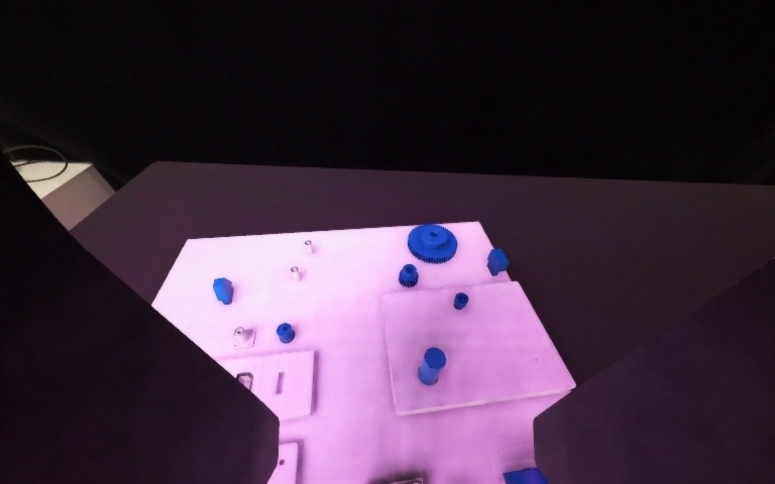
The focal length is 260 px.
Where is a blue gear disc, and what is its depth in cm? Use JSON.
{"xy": [421, 247], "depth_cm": 32.1}
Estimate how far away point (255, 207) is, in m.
0.39
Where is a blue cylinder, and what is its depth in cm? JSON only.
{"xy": [431, 362], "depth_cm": 18.9}
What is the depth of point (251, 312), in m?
0.27
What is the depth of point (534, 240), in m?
0.36
